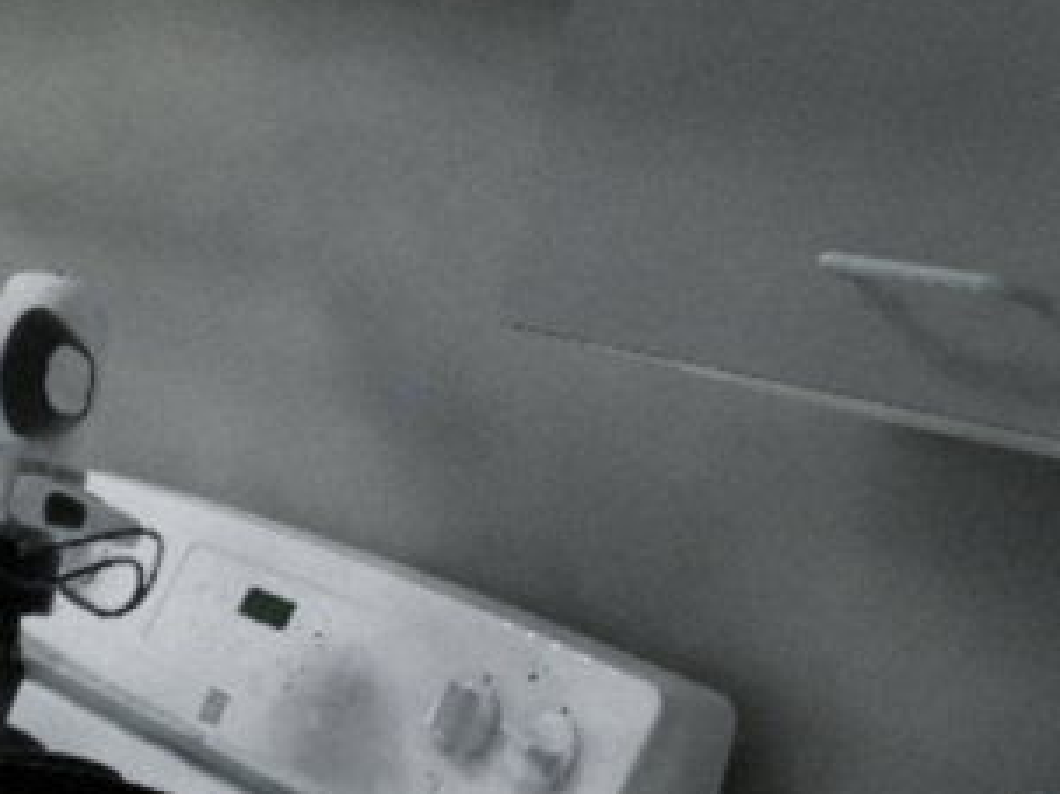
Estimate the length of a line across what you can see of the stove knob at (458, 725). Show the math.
Physical size ~ 5.3 cm
Edge pixels: (444, 754), (481, 682)
Apparent size = sqrt((481 - 444)**2 + (754 - 682)**2) = 81 px
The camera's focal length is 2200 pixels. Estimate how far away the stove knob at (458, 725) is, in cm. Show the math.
Distance = focal length * physical size / apparent size = 2200 * 5.3 / 81 = 144.0 cm
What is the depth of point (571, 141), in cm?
115.4
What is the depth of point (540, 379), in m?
1.599
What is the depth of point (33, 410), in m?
1.429
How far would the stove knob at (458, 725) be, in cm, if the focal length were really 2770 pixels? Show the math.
Distance = focal length * physical size / apparent size = 2770 * 5.3 / 81 = 181.2 cm
